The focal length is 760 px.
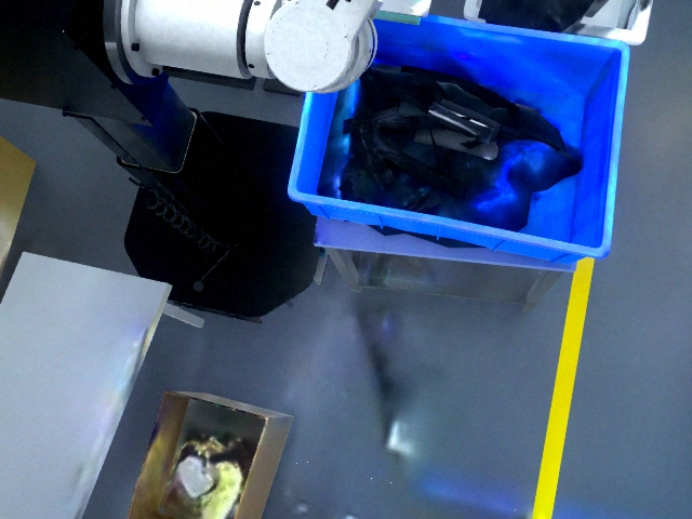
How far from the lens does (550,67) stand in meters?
1.48

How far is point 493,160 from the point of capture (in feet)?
4.86

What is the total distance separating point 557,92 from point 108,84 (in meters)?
0.93

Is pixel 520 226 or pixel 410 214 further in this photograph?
pixel 520 226

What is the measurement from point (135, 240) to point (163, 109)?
2.412 ft

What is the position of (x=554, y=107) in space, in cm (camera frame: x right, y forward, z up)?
(42.5, 156.0, 31.0)

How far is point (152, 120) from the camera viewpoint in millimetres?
1135

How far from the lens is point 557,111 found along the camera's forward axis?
1558 mm

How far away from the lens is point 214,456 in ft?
6.22

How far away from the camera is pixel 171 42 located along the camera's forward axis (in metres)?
0.93

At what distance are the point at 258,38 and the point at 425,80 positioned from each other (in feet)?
2.19

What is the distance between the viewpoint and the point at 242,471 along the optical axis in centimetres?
191.5

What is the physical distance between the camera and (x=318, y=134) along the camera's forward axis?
152.3 cm

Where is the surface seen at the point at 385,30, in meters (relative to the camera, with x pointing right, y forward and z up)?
(0.077, 1.492, 0.446)

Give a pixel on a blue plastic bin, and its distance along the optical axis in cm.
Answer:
[531, 64], 148.3 cm

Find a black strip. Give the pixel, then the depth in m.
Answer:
(460, 125), 1.462 m

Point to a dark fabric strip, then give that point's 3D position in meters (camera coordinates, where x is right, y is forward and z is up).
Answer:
(484,151), at (0.266, 1.466, 0.206)

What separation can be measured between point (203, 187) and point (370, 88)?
39.9 centimetres

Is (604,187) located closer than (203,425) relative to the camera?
Yes

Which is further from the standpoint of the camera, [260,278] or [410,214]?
[260,278]
